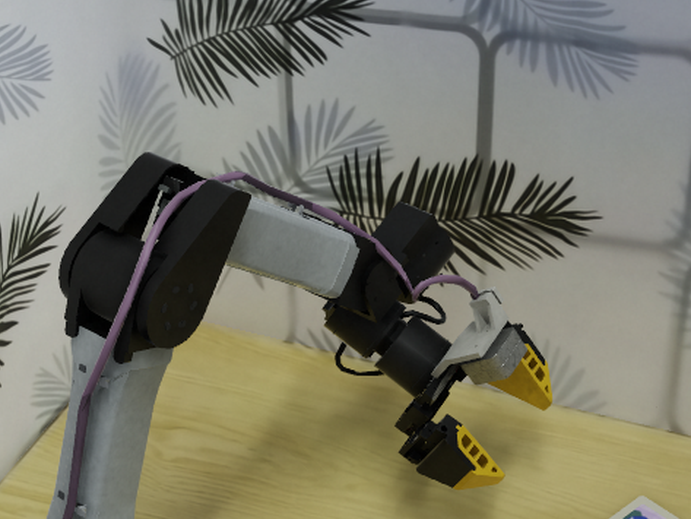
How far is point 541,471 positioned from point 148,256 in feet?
1.753

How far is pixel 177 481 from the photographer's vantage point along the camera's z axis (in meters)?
1.492

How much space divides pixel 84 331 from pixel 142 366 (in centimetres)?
5.0

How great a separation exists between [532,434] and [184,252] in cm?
53.8

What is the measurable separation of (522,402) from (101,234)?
567 millimetres

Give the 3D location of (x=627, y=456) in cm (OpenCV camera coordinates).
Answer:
(26.0, 18.2, 149.0)

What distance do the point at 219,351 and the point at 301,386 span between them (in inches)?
4.15

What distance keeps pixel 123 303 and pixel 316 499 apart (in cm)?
43.8

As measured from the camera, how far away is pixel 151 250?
109.9cm

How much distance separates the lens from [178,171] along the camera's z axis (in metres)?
1.165

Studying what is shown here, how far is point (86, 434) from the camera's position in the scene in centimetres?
114.6

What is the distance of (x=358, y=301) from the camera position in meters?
1.320

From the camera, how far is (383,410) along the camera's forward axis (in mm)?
1560

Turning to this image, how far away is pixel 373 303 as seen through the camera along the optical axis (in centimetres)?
132.6

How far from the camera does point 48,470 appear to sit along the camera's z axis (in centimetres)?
151.4

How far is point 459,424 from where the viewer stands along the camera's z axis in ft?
4.394

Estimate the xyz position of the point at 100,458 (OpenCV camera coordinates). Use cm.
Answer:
(-17.8, 14.3, 114.6)

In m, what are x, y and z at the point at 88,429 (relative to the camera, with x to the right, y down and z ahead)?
(-0.186, 0.122, 1.145)
